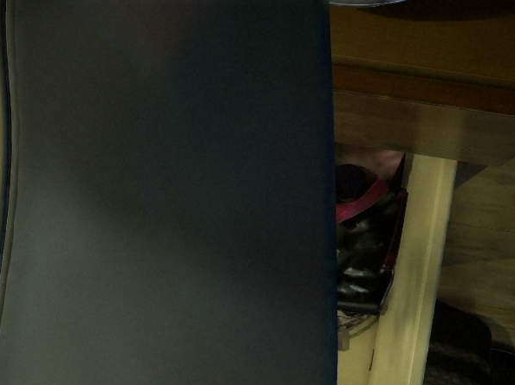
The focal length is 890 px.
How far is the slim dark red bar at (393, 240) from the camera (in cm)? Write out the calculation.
Actual span ≈ 7.1 cm
Edges: (385, 269), (407, 192)
Span in pixels = √((407 - 385)² + (269 - 192)²) = 80 px
Distance from the camera = focal length · actual span / span in pixels = 890 · 7.1 / 80 = 79.0 cm
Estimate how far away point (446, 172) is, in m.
0.666
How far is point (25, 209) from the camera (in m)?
0.133
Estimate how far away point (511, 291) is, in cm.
157.0
